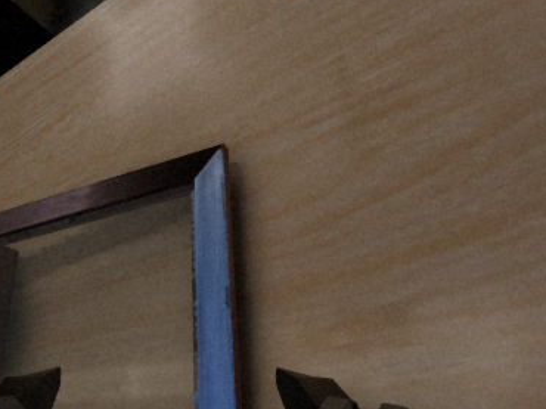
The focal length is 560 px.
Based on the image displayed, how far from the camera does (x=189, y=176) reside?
29.0 centimetres

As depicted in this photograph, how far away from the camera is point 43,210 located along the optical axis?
0.32m

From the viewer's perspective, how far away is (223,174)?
283 millimetres

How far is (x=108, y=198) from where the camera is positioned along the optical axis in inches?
11.96

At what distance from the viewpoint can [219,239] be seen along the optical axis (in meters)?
0.27

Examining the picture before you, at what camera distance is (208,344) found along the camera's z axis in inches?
9.65

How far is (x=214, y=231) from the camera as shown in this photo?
0.886 ft
